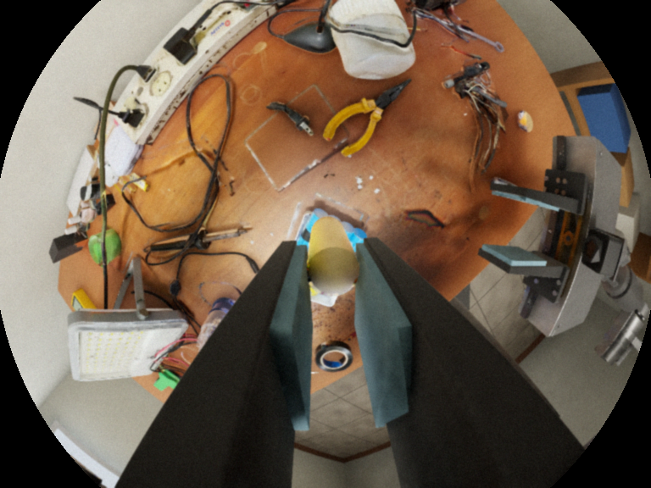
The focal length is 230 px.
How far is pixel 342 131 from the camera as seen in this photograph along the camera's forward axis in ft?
0.91

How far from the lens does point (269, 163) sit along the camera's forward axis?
0.29m

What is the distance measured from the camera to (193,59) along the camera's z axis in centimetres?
19.8

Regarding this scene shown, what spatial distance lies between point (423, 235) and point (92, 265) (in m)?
0.67

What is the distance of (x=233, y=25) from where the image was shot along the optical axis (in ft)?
0.61

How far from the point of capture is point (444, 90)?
255 mm

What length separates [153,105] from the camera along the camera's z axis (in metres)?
0.21

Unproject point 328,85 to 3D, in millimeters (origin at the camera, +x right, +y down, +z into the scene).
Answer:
(4, -212, 256)

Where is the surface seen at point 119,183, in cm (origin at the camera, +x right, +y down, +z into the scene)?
(-36.3, -10.7, 27.8)

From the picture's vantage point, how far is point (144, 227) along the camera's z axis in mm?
304

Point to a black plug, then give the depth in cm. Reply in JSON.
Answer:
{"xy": [132, 114], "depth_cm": 19.2}

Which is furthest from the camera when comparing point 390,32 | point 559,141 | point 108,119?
point 108,119

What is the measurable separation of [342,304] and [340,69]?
35.0cm

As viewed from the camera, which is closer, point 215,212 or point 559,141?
point 559,141

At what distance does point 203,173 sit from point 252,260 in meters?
0.15

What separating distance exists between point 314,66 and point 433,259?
1.106 feet

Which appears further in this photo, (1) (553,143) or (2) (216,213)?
(2) (216,213)

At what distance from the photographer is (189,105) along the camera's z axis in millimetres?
248

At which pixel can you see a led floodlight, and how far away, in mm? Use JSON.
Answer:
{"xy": [97, 330], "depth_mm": 176}
